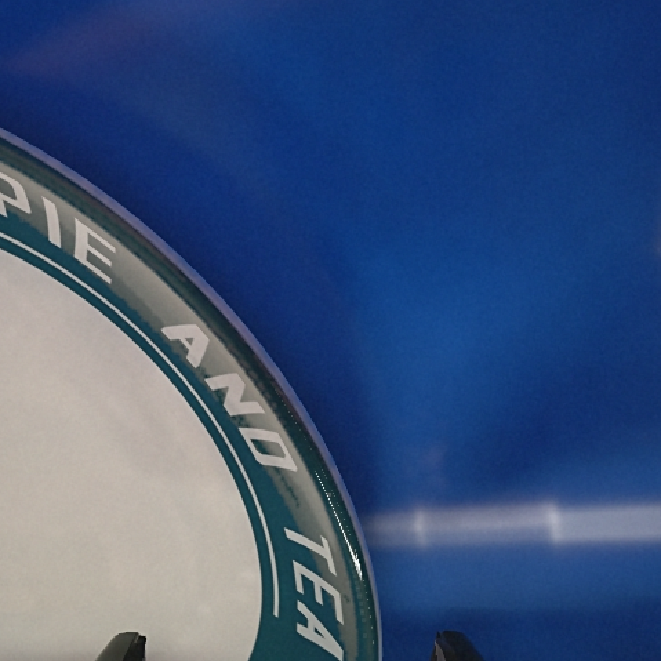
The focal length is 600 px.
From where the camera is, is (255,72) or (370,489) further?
(370,489)

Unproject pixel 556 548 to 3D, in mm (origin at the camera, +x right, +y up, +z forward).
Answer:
(38, -36, 104)

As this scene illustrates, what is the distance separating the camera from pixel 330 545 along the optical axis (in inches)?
3.57

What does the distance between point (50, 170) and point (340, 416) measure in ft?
0.191

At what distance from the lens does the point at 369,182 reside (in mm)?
86

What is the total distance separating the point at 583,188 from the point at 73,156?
76 millimetres

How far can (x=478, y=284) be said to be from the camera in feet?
0.290

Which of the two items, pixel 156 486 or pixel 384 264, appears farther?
pixel 156 486

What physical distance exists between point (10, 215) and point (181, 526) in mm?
64

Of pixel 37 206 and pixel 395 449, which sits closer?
pixel 37 206

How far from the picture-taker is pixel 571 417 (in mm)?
94

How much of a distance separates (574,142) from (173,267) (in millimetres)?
54

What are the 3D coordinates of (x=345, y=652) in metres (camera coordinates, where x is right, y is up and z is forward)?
(0.002, -0.052, 0.099)

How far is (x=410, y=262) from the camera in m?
0.089

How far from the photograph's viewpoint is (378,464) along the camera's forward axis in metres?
0.104

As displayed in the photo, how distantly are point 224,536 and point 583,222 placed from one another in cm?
8.0

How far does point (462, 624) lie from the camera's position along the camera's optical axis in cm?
11.5

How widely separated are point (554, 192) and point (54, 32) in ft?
0.249

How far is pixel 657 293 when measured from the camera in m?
0.084

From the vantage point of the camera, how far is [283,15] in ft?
0.259

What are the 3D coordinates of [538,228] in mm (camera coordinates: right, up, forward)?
(28, 14, 84)
